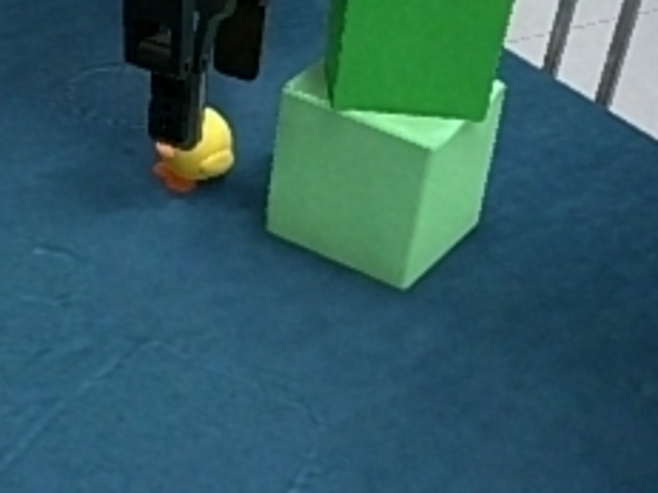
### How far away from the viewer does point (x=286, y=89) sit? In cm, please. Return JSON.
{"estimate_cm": 58.3}

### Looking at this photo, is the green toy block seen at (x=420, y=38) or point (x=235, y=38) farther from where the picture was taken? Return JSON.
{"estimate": "point (x=235, y=38)"}

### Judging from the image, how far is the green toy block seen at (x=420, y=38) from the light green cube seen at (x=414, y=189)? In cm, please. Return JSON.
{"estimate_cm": 5.9}

